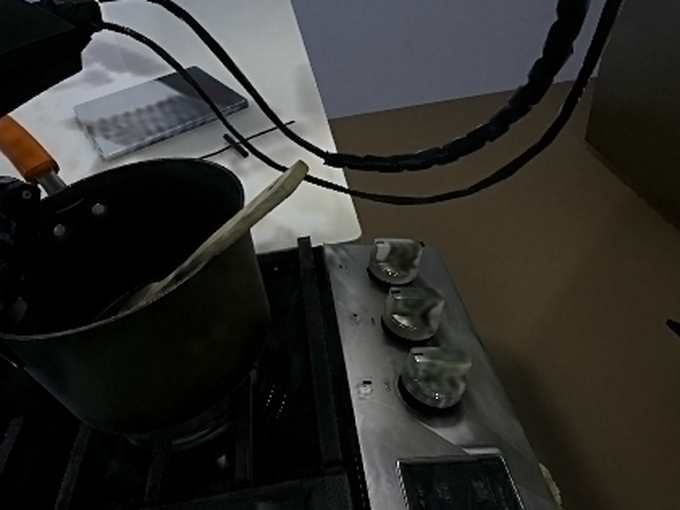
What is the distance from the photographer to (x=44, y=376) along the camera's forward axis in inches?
12.33

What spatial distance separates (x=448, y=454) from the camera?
381 millimetres

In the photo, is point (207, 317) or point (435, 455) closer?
point (207, 317)

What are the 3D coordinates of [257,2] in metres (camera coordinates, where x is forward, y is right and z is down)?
(1.507, -0.254, -0.796)

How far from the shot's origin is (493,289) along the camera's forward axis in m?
1.73

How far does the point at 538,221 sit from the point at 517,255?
0.760ft

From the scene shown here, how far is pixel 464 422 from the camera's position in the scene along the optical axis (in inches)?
15.92

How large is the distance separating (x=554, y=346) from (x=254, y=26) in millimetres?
1269

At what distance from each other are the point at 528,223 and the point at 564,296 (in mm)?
400

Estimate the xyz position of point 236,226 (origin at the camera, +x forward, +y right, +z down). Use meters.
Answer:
(0.278, -0.057, -0.017)

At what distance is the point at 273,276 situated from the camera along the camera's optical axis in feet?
1.80

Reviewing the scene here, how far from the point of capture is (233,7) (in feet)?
4.90

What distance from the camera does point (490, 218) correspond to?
202.5 centimetres

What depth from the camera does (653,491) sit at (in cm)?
120.1

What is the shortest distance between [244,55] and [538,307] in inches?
47.12

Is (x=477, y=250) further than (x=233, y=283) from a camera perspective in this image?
Yes
